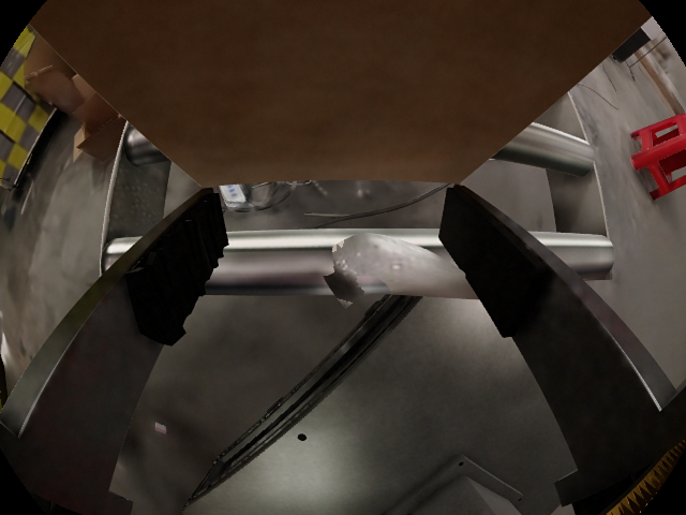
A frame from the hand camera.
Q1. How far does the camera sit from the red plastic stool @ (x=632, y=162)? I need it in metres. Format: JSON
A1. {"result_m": 0.785}

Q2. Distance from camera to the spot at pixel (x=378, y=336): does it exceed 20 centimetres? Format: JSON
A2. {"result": true}

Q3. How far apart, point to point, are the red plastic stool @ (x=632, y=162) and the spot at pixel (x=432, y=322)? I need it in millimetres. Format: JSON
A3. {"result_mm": 1681}

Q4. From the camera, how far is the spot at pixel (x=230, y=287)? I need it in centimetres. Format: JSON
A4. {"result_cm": 9.6}

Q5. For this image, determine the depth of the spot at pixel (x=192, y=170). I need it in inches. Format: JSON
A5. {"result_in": 3.1}

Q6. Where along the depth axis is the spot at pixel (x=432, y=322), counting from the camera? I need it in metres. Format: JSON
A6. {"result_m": 0.251}

